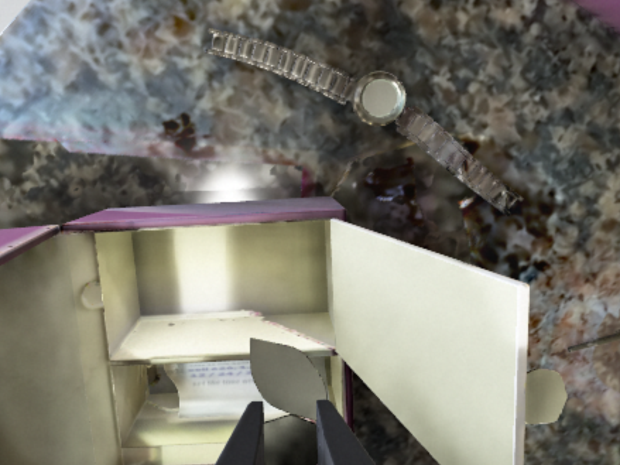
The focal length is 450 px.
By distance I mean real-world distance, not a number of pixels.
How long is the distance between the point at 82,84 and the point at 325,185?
0.123m

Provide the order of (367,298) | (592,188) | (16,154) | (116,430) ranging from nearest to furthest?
1. (367,298)
2. (116,430)
3. (16,154)
4. (592,188)

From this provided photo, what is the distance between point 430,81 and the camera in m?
0.212

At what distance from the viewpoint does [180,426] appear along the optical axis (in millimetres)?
201

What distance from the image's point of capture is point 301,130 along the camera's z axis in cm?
21.2

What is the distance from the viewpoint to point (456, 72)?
0.212 metres

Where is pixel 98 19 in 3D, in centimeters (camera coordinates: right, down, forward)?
(-9.6, -9.7, 19.6)

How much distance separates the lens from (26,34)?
0.640ft

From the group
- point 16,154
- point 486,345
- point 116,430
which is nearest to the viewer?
point 486,345

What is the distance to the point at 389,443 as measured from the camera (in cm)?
24.4

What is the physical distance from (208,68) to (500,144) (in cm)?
14.1

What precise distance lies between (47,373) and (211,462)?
76mm

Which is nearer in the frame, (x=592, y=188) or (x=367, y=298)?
(x=367, y=298)

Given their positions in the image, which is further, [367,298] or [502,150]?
[502,150]

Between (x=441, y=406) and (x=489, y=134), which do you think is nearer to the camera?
(x=441, y=406)

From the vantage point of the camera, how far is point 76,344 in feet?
0.553

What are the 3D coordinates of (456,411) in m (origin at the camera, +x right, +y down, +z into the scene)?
(0.033, 0.041, 0.108)

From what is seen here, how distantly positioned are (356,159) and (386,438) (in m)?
0.147

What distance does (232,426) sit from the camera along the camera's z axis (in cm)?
20.0

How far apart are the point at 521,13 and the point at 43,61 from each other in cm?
21.9

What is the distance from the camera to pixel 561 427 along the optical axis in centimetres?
24.9

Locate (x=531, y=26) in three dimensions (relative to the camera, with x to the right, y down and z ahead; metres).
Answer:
(0.099, -0.093, 0.211)

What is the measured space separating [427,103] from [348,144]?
0.134 feet
